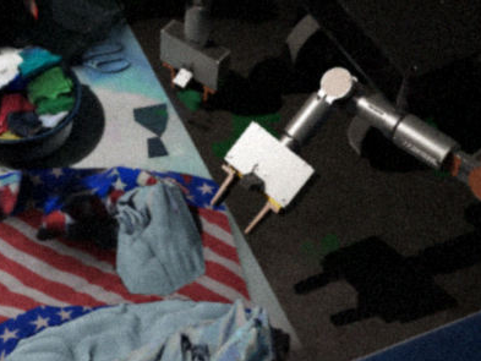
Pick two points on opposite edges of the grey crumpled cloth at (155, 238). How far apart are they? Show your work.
Physical span ≈ 15.7 cm
Edges: (117, 243), (199, 234)
Span in the image = √((199 - 117)² + (243 - 234)²) = 82 px
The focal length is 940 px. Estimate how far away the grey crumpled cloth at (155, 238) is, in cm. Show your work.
Depth = focal length × physical span / span in the image = 940 × 15.7 / 82 = 180.0 cm
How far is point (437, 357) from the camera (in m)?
1.422
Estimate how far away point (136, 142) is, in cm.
195.5
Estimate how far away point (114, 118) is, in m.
1.984
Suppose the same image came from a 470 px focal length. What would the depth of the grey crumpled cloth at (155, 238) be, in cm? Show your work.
Depth = focal length × physical span / span in the image = 470 × 15.7 / 82 = 90.0 cm
